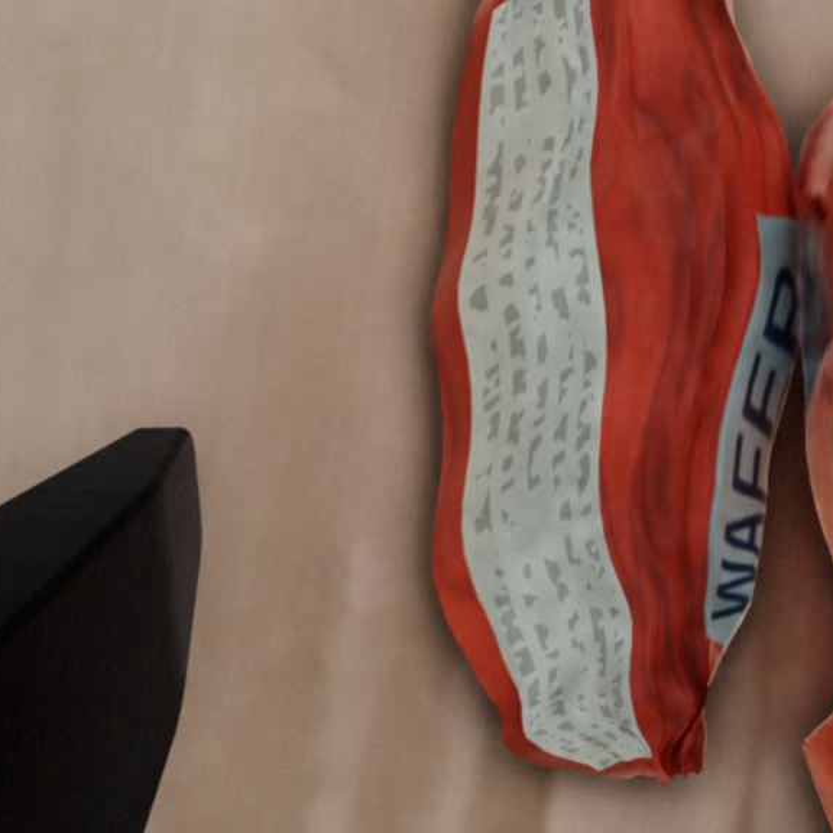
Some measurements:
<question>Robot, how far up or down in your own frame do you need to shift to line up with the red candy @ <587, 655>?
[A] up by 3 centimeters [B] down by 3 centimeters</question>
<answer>[B]</answer>
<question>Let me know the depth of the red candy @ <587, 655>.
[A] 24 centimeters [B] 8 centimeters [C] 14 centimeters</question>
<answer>[C]</answer>
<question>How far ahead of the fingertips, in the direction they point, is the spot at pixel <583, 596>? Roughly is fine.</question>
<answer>2 centimeters</answer>
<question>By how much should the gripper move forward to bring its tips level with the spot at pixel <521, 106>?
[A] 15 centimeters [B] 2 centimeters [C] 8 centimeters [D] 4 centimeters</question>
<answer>[D]</answer>
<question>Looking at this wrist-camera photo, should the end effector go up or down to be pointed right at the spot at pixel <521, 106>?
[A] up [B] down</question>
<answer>[A]</answer>
